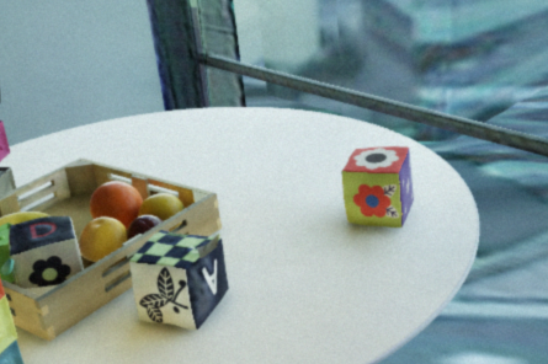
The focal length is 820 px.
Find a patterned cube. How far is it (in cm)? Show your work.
Position in the image: (177, 296)
Opposite edges: (131, 277), (227, 283)
Size in pixels = √((227 − 131)² + (283 − 277)²) = 96 px
Real size ≈ 11.4 cm
Distance from the camera = focal length × real size ÷ size in pixels = 820 × 11.4 ÷ 96 = 97.4 cm
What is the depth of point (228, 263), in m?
1.039
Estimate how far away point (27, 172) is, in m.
1.369
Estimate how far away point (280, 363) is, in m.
0.848
